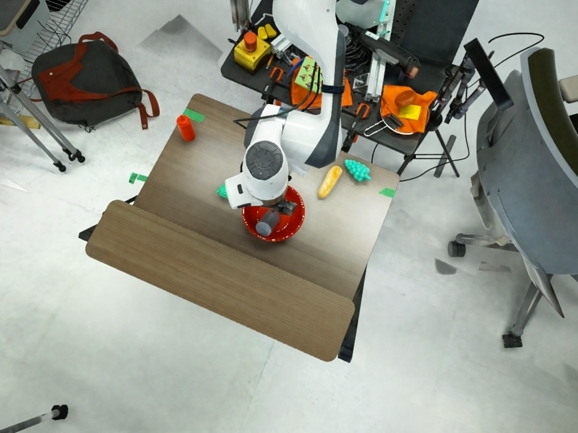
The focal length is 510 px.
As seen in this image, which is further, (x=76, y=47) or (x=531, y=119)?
(x=76, y=47)

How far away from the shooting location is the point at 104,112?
213.3cm

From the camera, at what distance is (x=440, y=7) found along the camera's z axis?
155.5 cm

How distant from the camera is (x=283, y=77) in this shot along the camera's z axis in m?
1.455

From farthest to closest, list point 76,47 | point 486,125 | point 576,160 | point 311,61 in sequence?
point 76,47 > point 486,125 > point 311,61 > point 576,160

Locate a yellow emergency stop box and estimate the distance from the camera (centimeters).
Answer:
(250,55), 142.4 centimeters

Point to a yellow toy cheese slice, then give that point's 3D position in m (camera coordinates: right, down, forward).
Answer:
[415, 111], at (0.350, -0.292, 1.417)

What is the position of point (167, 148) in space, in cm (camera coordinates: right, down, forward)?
(-33.2, -18.6, 139.9)

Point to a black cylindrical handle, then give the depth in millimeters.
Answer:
(386,48), 1404 millimeters

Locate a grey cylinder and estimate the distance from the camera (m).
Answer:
(268,226), 1.270 m

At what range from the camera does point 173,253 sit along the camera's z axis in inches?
46.62

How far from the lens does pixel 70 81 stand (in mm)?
2065

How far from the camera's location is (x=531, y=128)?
4.071 feet

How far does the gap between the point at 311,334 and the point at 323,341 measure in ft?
0.103

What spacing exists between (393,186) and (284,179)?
0.509m

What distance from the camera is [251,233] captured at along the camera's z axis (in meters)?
1.284

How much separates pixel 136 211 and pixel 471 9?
1.160 m

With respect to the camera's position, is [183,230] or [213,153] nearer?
[183,230]

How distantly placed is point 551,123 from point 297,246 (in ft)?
2.122

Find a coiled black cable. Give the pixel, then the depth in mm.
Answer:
(347, 53), 1435 mm

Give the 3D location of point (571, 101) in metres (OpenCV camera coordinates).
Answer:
(0.836, -0.340, 1.510)

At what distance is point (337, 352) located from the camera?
3.715 feet
